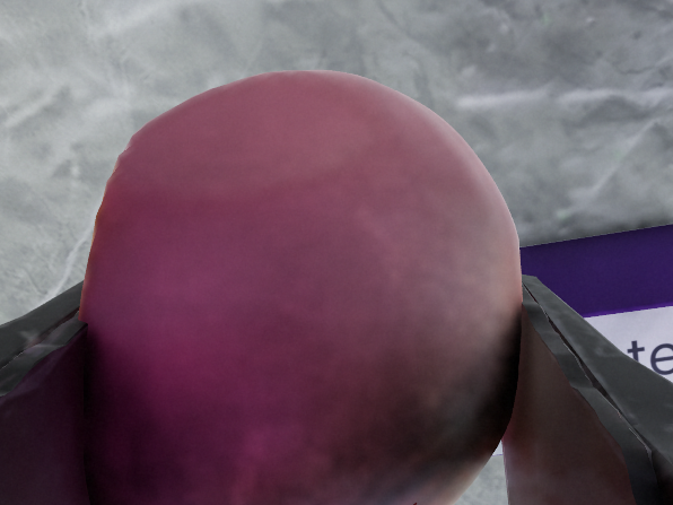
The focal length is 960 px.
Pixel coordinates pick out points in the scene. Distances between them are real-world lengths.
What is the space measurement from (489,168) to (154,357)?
0.633 feet

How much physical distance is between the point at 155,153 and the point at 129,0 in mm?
155

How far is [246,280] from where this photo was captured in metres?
0.106

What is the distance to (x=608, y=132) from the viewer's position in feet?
0.906

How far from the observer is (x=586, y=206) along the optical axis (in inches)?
11.40

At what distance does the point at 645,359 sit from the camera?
10.59 inches

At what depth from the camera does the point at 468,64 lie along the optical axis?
26.7 cm

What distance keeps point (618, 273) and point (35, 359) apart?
8.26 inches

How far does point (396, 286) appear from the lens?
0.358 ft

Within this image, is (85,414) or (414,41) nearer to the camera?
(85,414)

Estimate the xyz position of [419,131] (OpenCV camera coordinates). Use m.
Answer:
(0.011, -0.016, 0.125)

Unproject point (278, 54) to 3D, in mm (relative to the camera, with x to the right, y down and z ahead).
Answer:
(-16, -55, 268)

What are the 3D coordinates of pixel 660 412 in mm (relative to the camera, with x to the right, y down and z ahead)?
(31, 15, 90)

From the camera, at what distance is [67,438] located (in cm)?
10.7

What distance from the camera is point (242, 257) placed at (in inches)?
4.18

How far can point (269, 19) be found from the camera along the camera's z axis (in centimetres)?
26.3

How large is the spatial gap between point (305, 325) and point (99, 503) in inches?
1.33

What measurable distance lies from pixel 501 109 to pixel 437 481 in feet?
0.556

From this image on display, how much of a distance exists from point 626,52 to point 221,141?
6.87 inches
